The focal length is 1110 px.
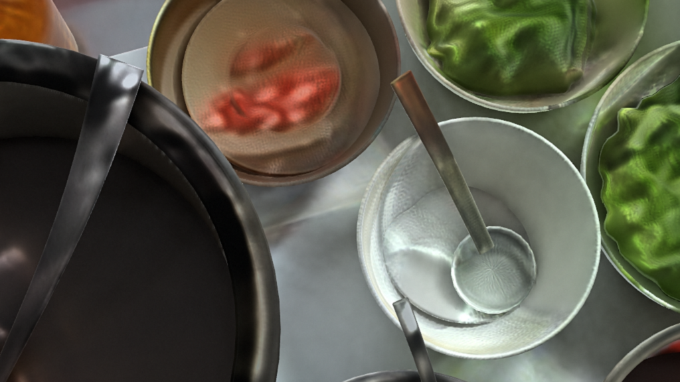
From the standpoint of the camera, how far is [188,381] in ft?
2.000

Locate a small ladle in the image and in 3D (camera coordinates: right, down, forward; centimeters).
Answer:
[402,312], at (3.0, 5.7, 52.4)

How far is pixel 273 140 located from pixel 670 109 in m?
0.230

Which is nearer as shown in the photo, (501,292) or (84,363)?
(84,363)

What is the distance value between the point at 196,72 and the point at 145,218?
94mm

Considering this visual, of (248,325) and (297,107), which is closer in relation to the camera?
(248,325)

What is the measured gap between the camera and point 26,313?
0.574 meters

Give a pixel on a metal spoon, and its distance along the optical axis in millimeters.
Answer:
(479, 271), 649 millimeters

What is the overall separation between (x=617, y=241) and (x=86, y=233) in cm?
29.9

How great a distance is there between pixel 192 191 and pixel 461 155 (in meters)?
0.173

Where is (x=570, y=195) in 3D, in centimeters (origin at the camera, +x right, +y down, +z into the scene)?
(12.8, 0.3, 61.4)

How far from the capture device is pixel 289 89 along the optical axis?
0.659 m

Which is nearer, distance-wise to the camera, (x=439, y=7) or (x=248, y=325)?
(x=248, y=325)

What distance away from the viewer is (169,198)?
628 millimetres

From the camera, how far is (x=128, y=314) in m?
0.615

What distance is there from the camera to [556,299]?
0.619 metres

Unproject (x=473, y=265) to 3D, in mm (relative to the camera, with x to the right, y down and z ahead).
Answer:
(78, 44, 649)

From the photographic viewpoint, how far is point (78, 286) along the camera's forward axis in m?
0.617

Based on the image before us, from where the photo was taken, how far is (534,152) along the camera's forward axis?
61.6 centimetres
